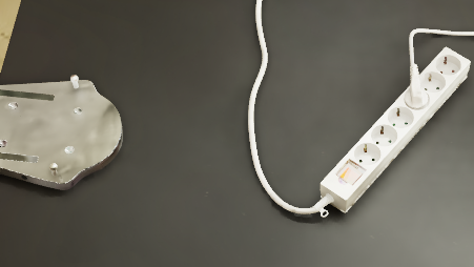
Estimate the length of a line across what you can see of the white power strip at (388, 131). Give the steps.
Real span ~ 5.6 cm
Opposite edges: (377, 121), (404, 146)
Span in the image = sqrt((404 - 377)**2 + (146 - 121)**2) = 37 px
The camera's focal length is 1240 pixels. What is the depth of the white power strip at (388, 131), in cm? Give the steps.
Depth = focal length * real span / span in the image = 1240 * 5.6 / 37 = 187.7 cm
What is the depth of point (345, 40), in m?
1.99
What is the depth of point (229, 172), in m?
1.85
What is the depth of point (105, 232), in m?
1.79
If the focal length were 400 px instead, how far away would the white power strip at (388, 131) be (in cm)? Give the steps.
Depth = focal length * real span / span in the image = 400 * 5.6 / 37 = 60.5 cm
